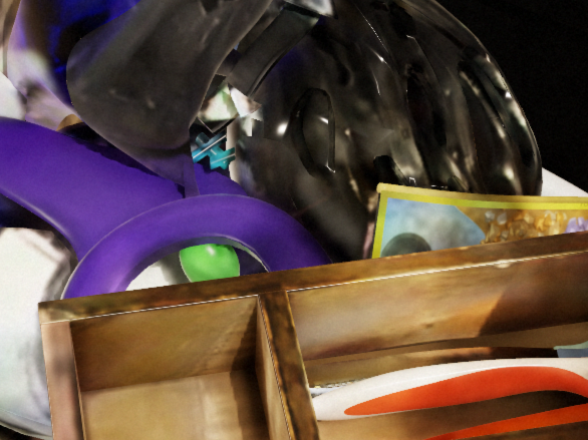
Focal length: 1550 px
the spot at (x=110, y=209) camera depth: 98.6 cm
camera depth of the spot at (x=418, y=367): 50.1 cm
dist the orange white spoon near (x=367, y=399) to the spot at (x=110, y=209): 51.2 cm
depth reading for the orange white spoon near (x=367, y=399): 49.7 cm
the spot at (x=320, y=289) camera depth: 48.8 cm
